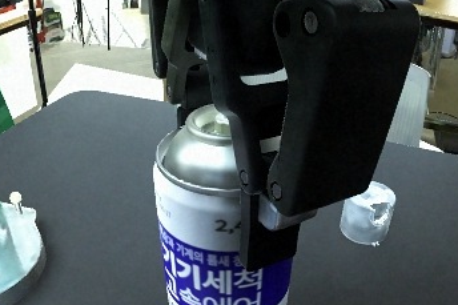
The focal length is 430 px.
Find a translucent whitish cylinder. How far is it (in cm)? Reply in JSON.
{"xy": [365, 217], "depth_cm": 45.9}
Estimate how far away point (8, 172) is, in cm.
58.4
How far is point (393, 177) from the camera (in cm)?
59.9
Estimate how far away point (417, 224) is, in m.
0.505
